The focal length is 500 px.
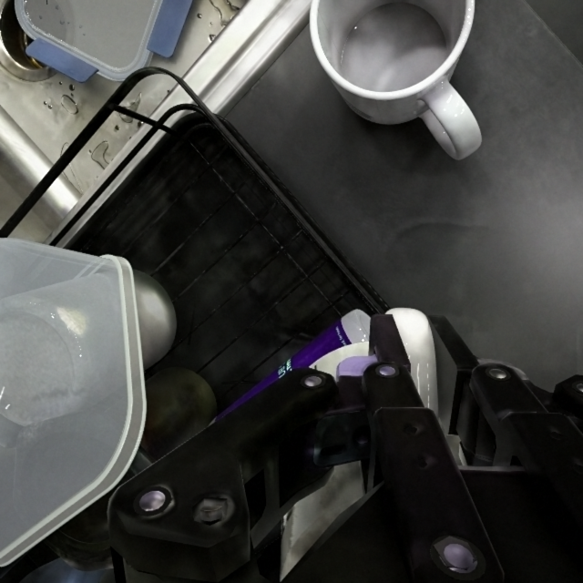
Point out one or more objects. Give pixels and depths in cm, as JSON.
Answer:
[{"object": "black dish rack", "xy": [157, 125], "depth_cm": 32.6}]

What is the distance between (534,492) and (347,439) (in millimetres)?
42

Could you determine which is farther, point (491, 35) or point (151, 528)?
point (491, 35)

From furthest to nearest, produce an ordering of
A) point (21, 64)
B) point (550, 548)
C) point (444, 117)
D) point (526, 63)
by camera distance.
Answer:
point (21, 64) → point (526, 63) → point (444, 117) → point (550, 548)

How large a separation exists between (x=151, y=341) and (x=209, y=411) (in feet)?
0.248

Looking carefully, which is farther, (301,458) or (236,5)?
(236,5)

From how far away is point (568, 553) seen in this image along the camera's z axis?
74 mm

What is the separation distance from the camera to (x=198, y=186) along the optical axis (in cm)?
39.5

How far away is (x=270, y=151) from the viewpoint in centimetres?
39.5

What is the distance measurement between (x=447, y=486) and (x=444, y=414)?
2.50 inches

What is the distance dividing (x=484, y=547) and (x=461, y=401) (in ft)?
0.219

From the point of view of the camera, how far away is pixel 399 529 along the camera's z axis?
0.074 m

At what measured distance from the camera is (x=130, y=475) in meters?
0.276

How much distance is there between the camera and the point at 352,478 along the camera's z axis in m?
0.138

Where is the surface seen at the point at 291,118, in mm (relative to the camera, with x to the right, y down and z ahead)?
(0, -135, 387)

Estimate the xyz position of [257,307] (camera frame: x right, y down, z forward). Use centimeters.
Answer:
(-2.8, 1.3, 40.6)

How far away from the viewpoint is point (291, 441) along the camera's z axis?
0.392ft

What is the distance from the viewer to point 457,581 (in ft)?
0.205
